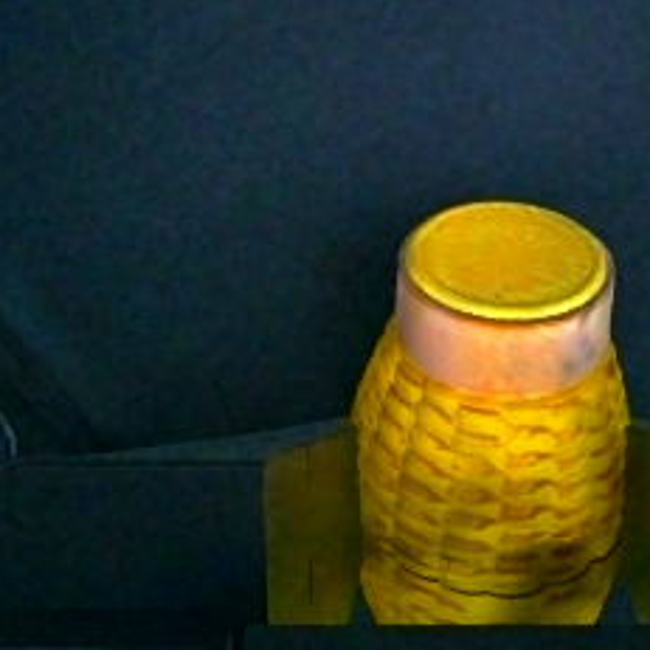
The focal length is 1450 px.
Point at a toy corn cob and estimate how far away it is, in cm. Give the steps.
Position in the image: (507, 389)
Edge pixels: (491, 203), (491, 590)
Size in the image = 590 - 203 = 387 px
Real size ≈ 4.9 cm
Depth = focal length * real size / size in the image = 1450 * 4.9 / 387 = 18.4 cm
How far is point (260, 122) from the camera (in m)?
0.215
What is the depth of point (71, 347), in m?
0.231
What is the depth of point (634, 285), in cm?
22.7
